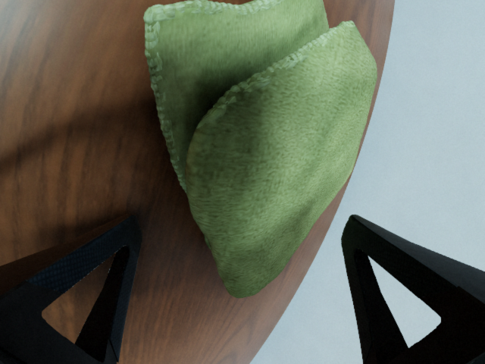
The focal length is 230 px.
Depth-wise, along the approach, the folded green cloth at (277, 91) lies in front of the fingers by 0.7 centimetres.
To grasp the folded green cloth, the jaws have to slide right.
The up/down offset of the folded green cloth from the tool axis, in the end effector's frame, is 5.4 centimetres up.
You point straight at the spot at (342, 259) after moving 13.3 centimetres right and 16.1 centimetres down.
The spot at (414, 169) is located 23.6 centimetres from the end effector's fingertips.
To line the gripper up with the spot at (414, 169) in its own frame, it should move 20.0 centimetres right and 3.2 centimetres down.
